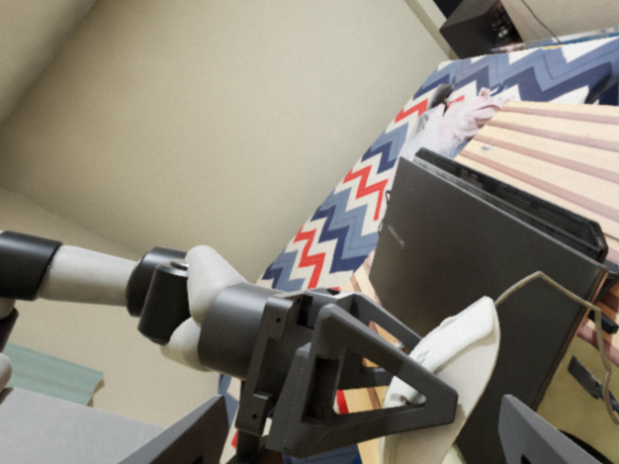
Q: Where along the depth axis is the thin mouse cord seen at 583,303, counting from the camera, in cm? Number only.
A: 15.9
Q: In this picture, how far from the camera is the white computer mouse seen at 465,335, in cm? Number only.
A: 15.9
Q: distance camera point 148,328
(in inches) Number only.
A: 10.1
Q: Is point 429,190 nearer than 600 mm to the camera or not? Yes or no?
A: yes
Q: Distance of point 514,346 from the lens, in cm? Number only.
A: 23.9
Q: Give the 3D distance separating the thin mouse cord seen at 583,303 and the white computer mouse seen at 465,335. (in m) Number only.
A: 0.076
